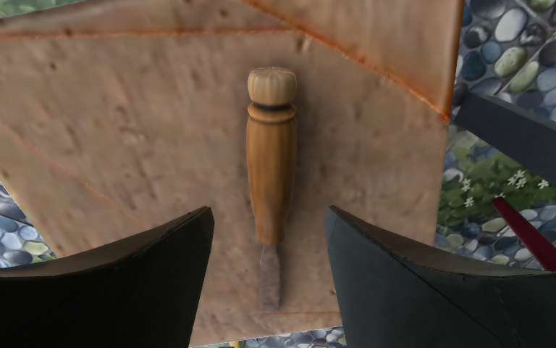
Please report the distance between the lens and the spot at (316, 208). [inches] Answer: 6.1
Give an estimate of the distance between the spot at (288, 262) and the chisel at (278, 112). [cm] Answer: 10.1
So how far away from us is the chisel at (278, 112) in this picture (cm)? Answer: 10.9
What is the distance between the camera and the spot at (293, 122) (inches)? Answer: 4.5
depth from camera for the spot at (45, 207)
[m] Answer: 0.152
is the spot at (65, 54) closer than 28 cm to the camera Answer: Yep
